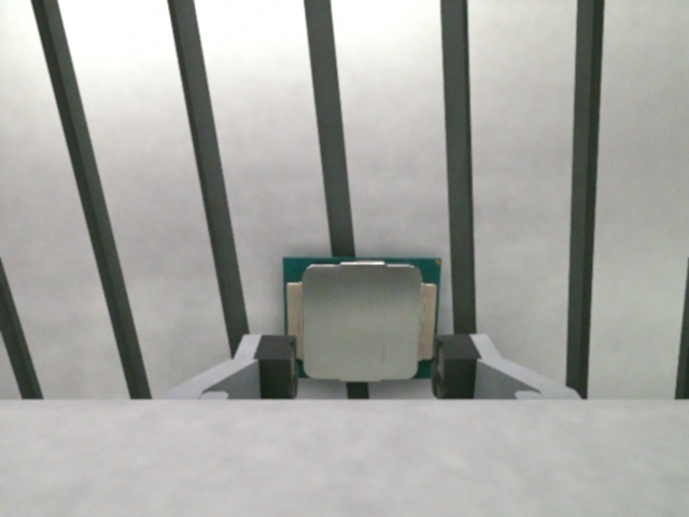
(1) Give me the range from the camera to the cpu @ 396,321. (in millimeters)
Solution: 177 millimeters
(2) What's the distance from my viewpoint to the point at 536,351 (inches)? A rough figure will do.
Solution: 7 inches
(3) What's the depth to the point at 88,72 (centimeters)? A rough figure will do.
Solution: 16 centimeters
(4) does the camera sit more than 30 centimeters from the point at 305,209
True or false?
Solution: false
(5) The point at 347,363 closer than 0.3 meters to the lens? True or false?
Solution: true
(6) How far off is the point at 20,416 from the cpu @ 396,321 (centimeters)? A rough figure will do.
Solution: 11 centimeters
